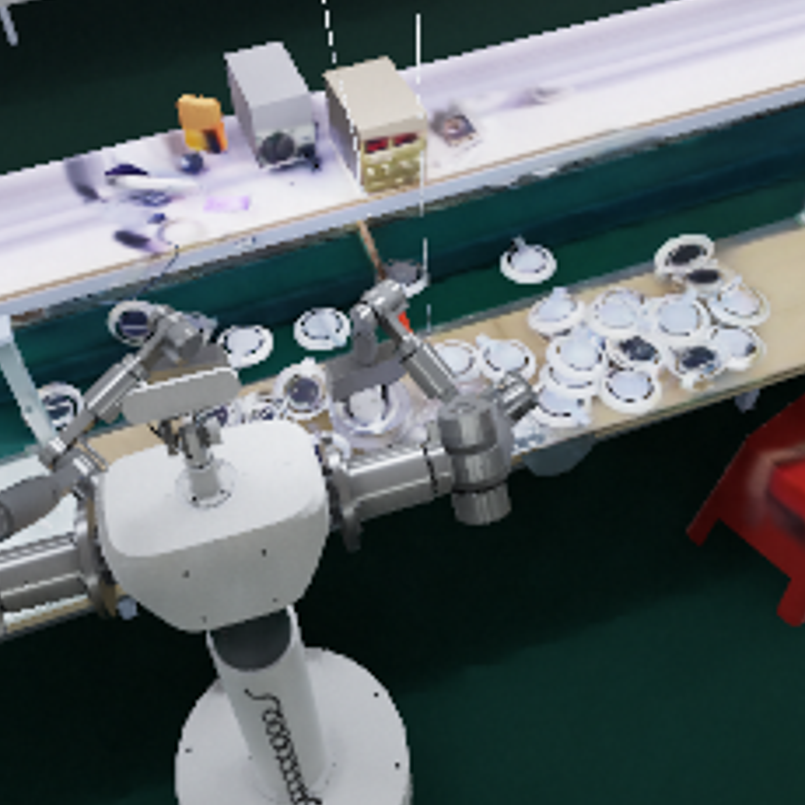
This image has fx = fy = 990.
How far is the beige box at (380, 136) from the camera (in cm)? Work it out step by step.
Real span ≈ 26.9 cm
Opposite edges: (362, 63), (394, 188)
Span in pixels = sqrt((394 - 362)^2 + (188 - 63)^2) = 129 px
Depth = focal length * real span / span in pixels = 990 * 26.9 / 129 = 206.4 cm
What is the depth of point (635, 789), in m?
2.315
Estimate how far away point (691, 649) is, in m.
2.533
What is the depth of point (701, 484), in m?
2.864
